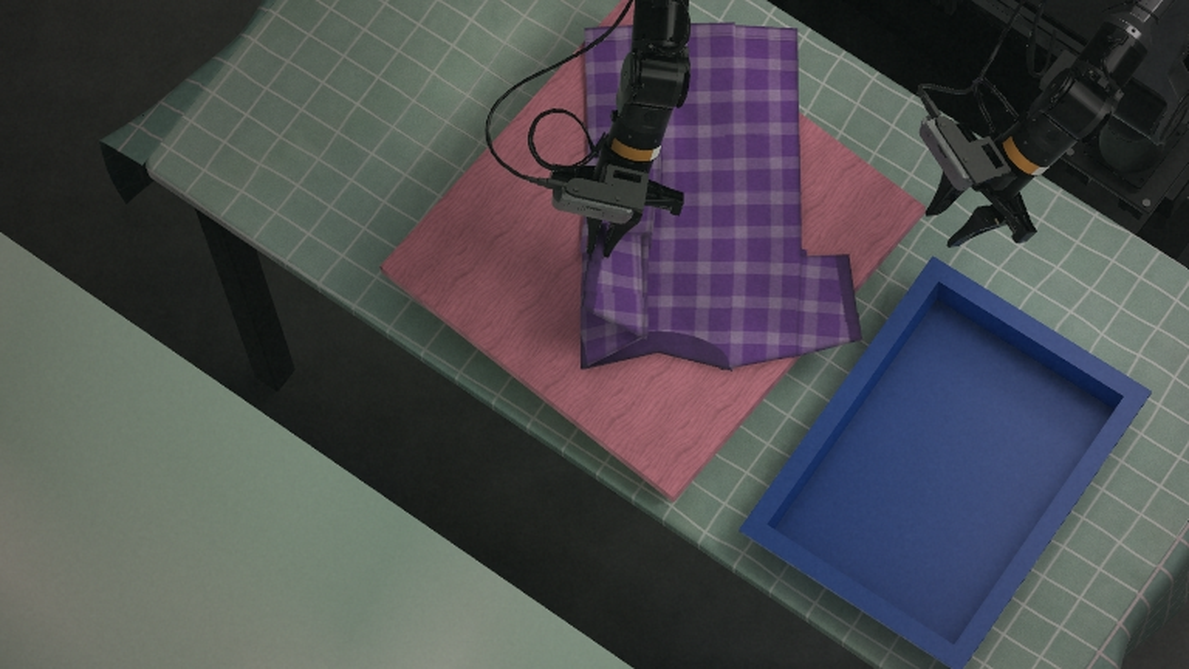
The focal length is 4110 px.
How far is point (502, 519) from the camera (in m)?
5.314
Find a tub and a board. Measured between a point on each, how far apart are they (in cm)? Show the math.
Tub: pixel (900, 443), depth ≈ 453.3 cm
Board: pixel (527, 271), depth ≈ 453.1 cm
Offset across the image ≈ 45.3 cm
Depth offset = 453.3 - 453.1 = 0.2 cm
Distance = √(offset across the image² + depth offset²) = √(45.3² + 0.2²) = 45.3 cm
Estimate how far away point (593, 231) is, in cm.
440.8
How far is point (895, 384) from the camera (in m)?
4.557
